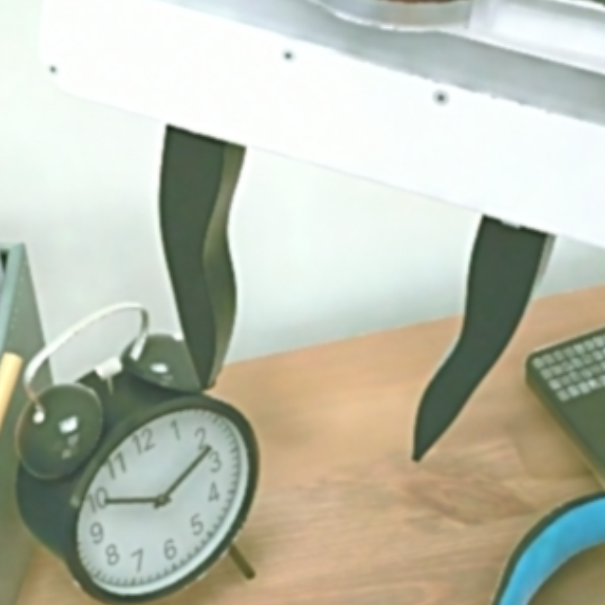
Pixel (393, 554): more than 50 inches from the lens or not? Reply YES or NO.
NO.
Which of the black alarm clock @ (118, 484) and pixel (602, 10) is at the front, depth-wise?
Pixel (602, 10).
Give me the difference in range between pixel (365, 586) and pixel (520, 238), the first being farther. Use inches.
10.9 inches.
